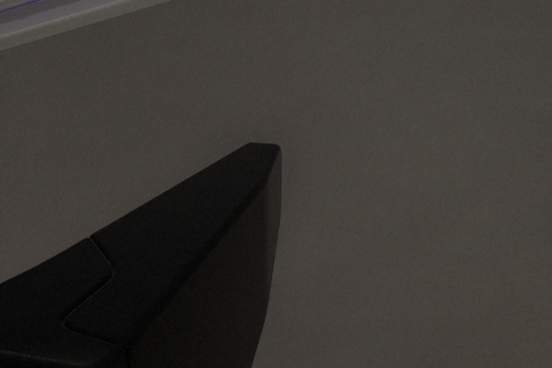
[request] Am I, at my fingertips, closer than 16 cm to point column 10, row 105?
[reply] yes
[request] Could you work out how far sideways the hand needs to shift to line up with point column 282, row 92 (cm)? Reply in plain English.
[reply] To line the gripper up with point column 282, row 92, it needs to move 2.3 cm left.
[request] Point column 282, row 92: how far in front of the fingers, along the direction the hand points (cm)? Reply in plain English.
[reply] To be level with point column 282, row 92, the gripper must still advance 3.9 cm.
